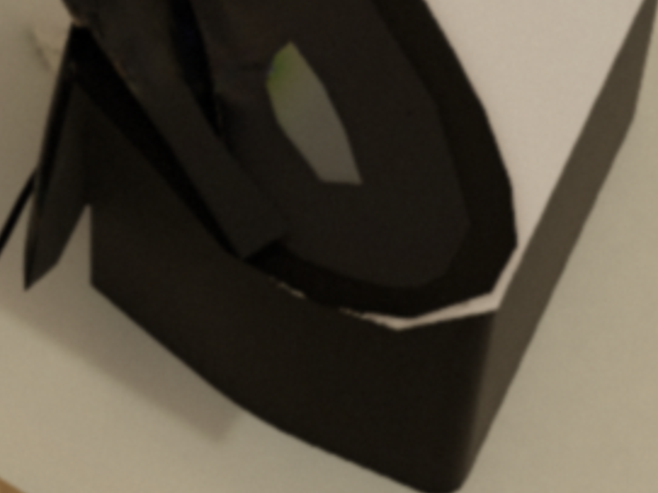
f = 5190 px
Depth reading at point x=176, y=6? Roughly is fine. Around 4.3 m.
In this photo, does point x=532, y=270 lie less than 2 m from the point the shot was taken from? Reply YES or NO. NO.
In this image, is point x=464, y=445 over 10 m away from the camera? Reply YES or NO. NO.
Estimate the distance from the camera to point x=525, y=44. Roughly is fine. Roughly 4.4 m.
Tell me how far into the scene point x=292, y=18 sits, measured from the camera. Roughly is fine. Around 4.3 m.
